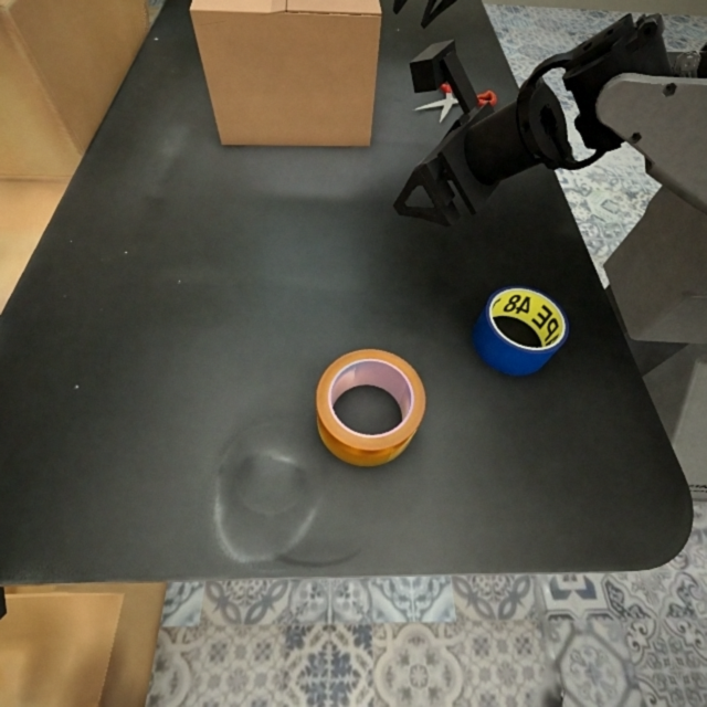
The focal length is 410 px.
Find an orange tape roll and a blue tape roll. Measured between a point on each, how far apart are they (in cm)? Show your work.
Orange tape roll: at (372, 367), depth: about 40.5 cm
Blue tape roll: at (524, 361), depth: about 43.0 cm
Difference across the image: about 16.1 cm
Depth difference = 43.0 - 40.5 = 2.5 cm
Distance = sqrt(difference across the image^2 + depth difference^2) = sqrt(16.1^2 + 2.5^2) = 16.3 cm
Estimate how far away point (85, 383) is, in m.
0.425
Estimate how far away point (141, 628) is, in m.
0.820
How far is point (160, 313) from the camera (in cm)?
47.5
